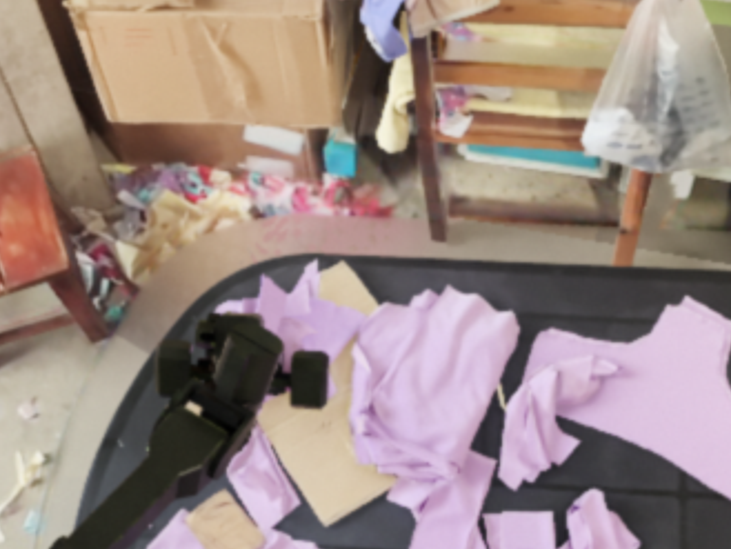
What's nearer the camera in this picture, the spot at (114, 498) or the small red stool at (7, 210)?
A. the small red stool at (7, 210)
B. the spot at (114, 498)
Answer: B
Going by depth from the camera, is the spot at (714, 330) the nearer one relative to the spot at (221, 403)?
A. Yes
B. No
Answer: B
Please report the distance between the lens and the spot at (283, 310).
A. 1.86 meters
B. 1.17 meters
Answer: A
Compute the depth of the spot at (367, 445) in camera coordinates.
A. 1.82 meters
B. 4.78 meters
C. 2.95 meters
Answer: A
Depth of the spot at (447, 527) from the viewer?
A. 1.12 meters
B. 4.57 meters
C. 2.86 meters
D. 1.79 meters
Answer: D
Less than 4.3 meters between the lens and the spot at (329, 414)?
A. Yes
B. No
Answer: A
